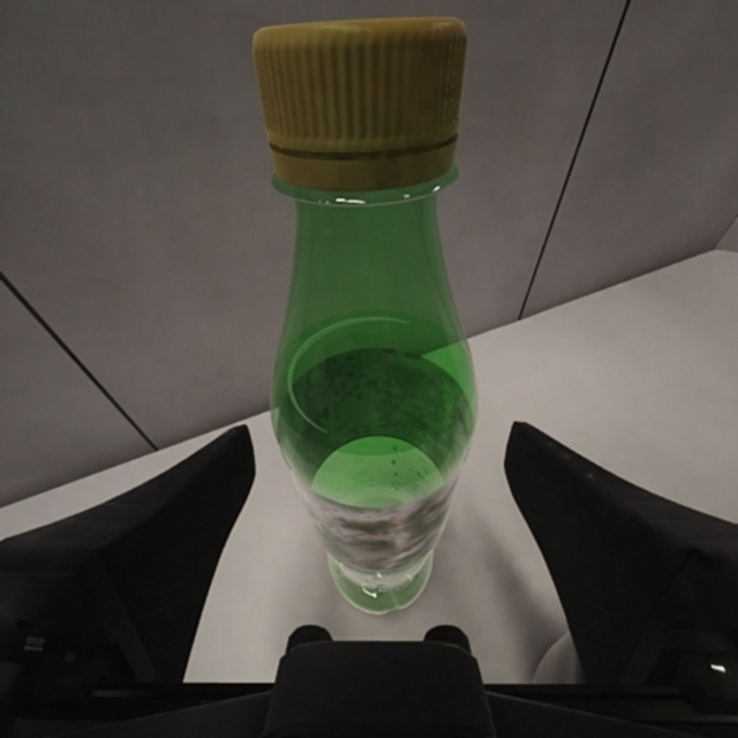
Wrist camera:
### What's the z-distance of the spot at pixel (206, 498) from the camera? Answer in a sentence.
The spot at pixel (206, 498) has a depth from the camera of 0.095 meters.

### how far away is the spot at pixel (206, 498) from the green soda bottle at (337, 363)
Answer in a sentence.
Going straight from the green soda bottle at (337, 363) to the spot at pixel (206, 498) covers 0.063 meters.

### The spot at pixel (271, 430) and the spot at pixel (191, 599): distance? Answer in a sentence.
The estimated distance from the spot at pixel (191, 599) to the spot at pixel (271, 430) is 0.214 meters.

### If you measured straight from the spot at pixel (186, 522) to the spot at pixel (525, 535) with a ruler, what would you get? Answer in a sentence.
Measured point to point, the spot at pixel (186, 522) and the spot at pixel (525, 535) are 0.223 meters apart.

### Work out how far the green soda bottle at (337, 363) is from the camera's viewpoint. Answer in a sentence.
In camera coordinates, the green soda bottle at (337, 363) has a depth of 0.065 meters.

